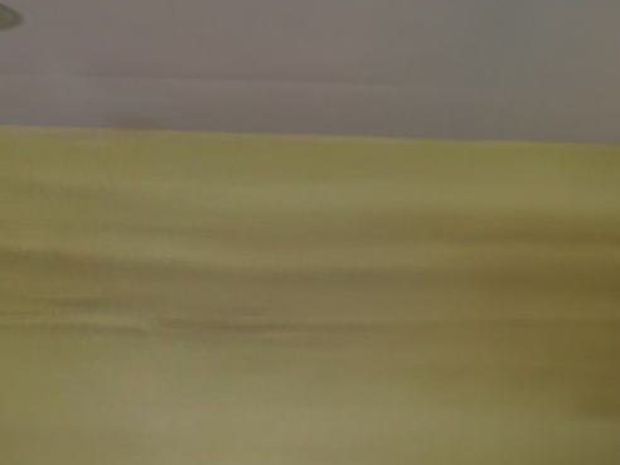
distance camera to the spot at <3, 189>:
40.8 centimeters
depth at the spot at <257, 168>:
39.7 centimeters
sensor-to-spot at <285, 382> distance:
37.9 centimeters
